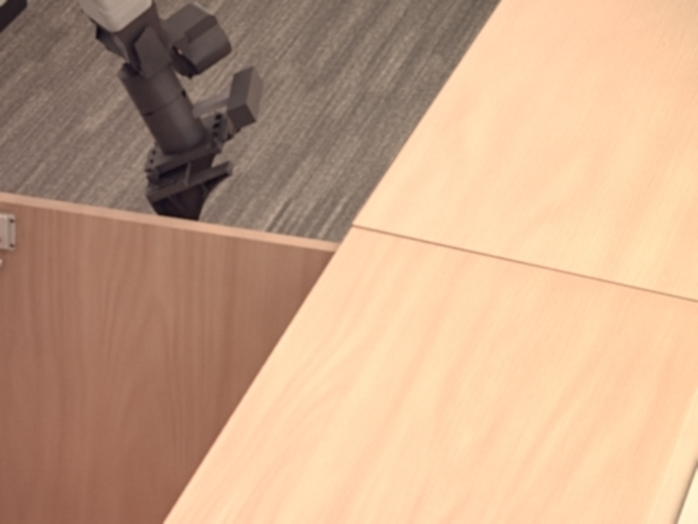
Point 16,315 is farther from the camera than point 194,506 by 0.56 m.
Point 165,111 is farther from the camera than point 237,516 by 0.48 m.
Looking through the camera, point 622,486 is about 2.58 m away.
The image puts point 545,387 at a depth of 2.71 m.
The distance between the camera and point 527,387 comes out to 2.71 m.
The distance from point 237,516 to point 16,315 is 0.65 m.
